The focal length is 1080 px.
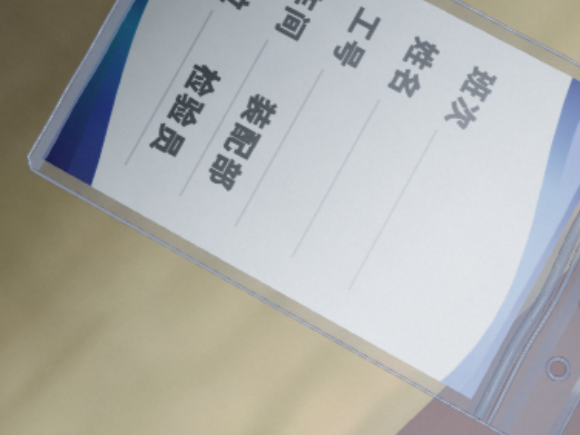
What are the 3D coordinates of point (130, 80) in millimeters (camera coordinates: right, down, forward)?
(-32, -27, 216)

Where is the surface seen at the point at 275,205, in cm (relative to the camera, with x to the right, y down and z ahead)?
(-0.3, -0.2, 21.2)

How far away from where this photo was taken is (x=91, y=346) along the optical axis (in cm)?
21.3

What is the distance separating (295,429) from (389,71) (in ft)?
0.238

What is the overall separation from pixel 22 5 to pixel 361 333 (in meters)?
0.096

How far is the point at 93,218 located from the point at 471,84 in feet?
0.261

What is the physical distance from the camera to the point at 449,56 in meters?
0.212

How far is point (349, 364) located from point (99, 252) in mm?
54

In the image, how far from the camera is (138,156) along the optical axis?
0.215m

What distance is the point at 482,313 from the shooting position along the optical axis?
20.7cm

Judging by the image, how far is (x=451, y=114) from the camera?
0.211 m

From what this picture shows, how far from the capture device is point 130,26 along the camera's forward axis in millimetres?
217

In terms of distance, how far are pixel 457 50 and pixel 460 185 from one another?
1.06 inches

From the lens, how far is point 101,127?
0.707 ft

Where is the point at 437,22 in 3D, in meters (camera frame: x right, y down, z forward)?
(0.029, -0.039, 0.213)

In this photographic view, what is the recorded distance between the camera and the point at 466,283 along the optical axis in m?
0.208

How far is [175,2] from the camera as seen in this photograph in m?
0.217

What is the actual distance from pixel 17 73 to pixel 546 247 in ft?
0.366
